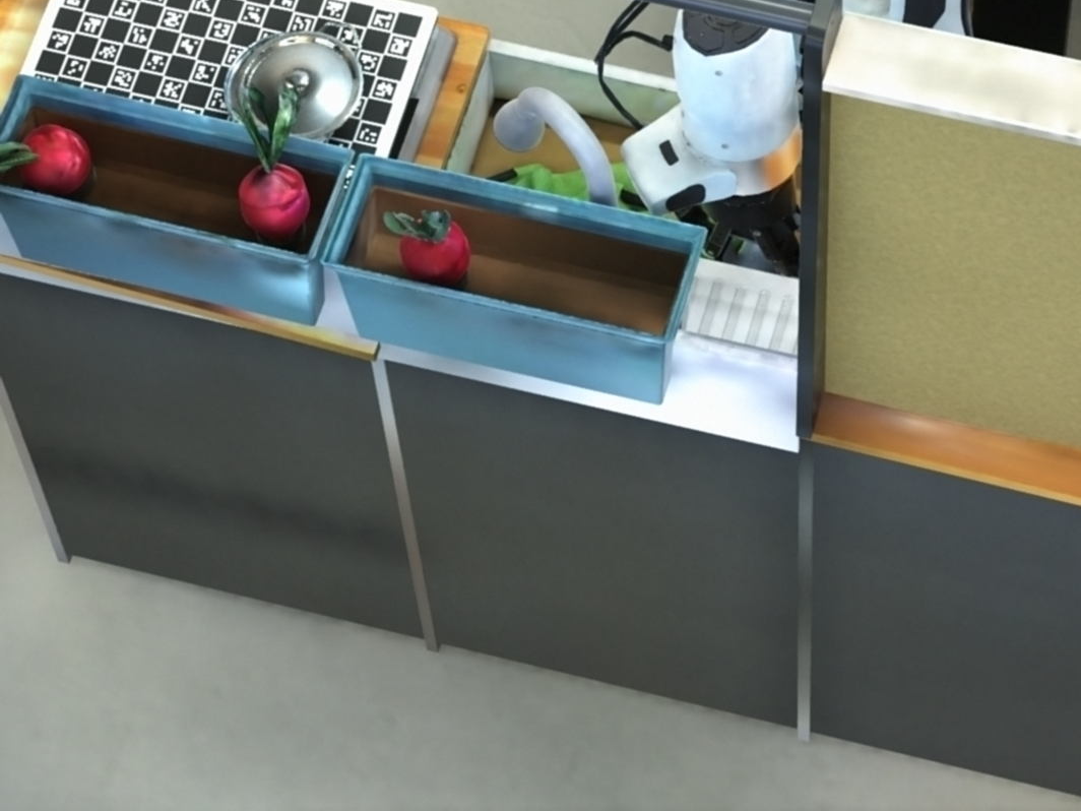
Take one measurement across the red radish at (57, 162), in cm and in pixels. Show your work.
Actual size ≈ 5.8 cm
Endpoints: (16, 142), (87, 176)
Size in pixels = √((87 - 16)² + (176 - 142)²) = 79 px
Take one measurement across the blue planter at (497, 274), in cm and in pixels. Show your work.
Actual size ≈ 26.8 cm
Endpoints: (328, 237), (687, 317)
Size in pixels = √((687 - 328)² + (317 - 237)²) = 368 px
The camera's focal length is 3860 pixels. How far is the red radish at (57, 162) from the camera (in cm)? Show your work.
Depth = focal length × actual size / size in pixels = 3860 × 5.8 / 79 = 283.4 cm
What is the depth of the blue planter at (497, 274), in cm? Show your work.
Depth = focal length × actual size / size in pixels = 3860 × 26.8 / 368 = 281.1 cm
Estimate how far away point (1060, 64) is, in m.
2.457
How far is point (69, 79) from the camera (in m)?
2.985
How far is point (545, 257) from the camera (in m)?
2.817
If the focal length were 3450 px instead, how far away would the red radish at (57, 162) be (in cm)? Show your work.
Depth = focal length × actual size / size in pixels = 3450 × 5.8 / 79 = 253.3 cm
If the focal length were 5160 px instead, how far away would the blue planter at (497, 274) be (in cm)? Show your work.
Depth = focal length × actual size / size in pixels = 5160 × 26.8 / 368 = 375.8 cm
